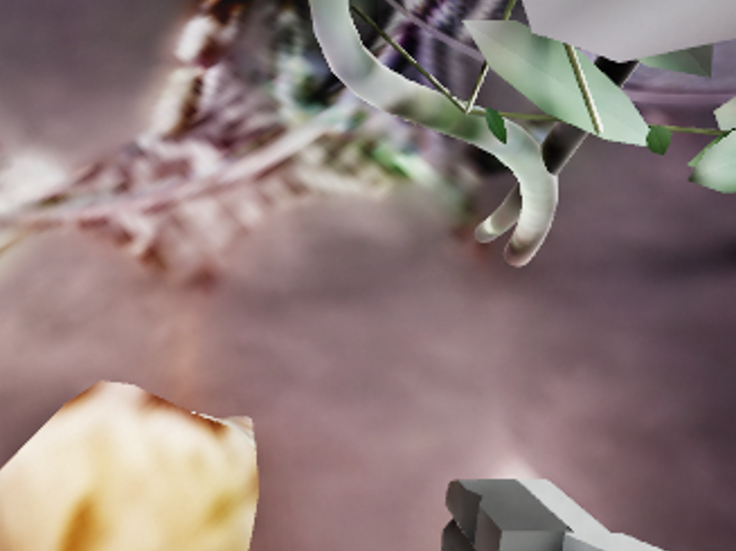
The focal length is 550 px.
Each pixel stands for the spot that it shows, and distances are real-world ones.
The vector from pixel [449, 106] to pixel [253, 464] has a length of 7 centimetres.
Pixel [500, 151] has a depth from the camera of 10 centimetres.
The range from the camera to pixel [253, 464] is 10 centimetres.
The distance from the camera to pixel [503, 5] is 17 centimetres.
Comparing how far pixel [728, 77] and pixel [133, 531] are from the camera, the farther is pixel [728, 77].
